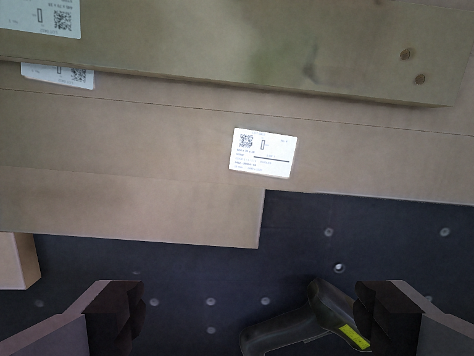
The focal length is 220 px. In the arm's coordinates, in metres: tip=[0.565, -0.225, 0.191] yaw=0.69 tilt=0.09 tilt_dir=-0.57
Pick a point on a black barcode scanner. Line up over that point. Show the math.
Black barcode scanner: pixel (319, 321)
Spot straight below the gripper: (237, 184)
Offset right in the picture ≈ 0.091 m
Offset up in the picture ≈ -0.153 m
Picture right, in the arm's axes = (cos(yaw), sin(yaw)) = (cos(0.69), sin(0.69)) = (0.771, 0.637)
Picture up, in the arm's axes = (-sin(yaw), cos(yaw)) = (-0.637, 0.771)
Move = offset right × picture right + offset up × picture up = 0.091 × (0.771, 0.637) + (-0.153) × (-0.637, 0.771) = (0.168, -0.060) m
Goal = tip + move = (0.565, -0.225) + (0.168, -0.060) = (0.733, -0.285) m
Length of the move = √(0.168² + (-0.060)²) = 0.178 m
Lined up already (within 0.02 m)? 0.178 ≥ 0.02, so no
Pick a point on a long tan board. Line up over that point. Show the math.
Long tan board: pixel (132, 88)
Spot straight below the gripper: (237, 184)
Offset right in the picture ≈ -0.095 m
Offset up in the picture ≈ 0.089 m
Picture right, in the arm's axes = (cos(yaw), sin(yaw)) = (cos(0.69), sin(0.69)) = (0.771, 0.637)
Picture up, in the arm's axes = (-sin(yaw), cos(yaw)) = (-0.637, 0.771)
Move = offset right × picture right + offset up × picture up = -0.095 × (0.771, 0.637) + 0.089 × (-0.637, 0.771) = (-0.130, 0.008) m
Goal = tip + move = (0.565, -0.225) + (-0.130, 0.008) = (0.435, -0.217) m
Length of the move = √((-0.130)² + 0.008²) = 0.130 m
Lined up already (within 0.02 m)? 0.130 ≥ 0.02, so no
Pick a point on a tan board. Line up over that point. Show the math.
Tan board: pixel (220, 204)
Spot straight below the gripper: (237, 184)
Offset right in the picture ≈ -0.018 m
Offset up in the picture ≈ -0.022 m
Picture right, in the arm's axes = (cos(yaw), sin(yaw)) = (cos(0.69), sin(0.69)) = (0.771, 0.637)
Picture up, in the arm's axes = (-sin(yaw), cos(yaw)) = (-0.637, 0.771)
Move = offset right × picture right + offset up × picture up = -0.018 × (0.771, 0.637) + (-0.022) × (-0.637, 0.771) = (0.000, -0.028) m
Goal = tip + move = (0.565, -0.225) + (0.000, -0.028) = (0.565, -0.253) m
Length of the move = √(0.000² + (-0.028)²) = 0.028 m
Lined up already (within 0.02 m)? 0.028 ≥ 0.02, so no
